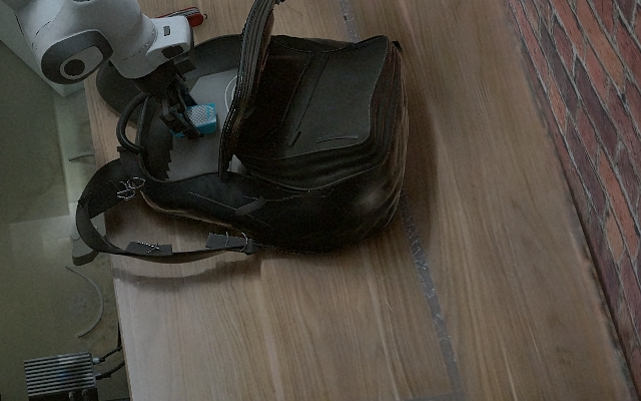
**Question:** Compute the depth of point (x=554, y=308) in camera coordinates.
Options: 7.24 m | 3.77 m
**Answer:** 3.77 m

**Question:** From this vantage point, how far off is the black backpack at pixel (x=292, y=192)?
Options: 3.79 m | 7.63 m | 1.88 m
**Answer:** 3.79 m

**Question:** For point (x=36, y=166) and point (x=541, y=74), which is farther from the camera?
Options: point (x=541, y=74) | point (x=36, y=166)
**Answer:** point (x=36, y=166)

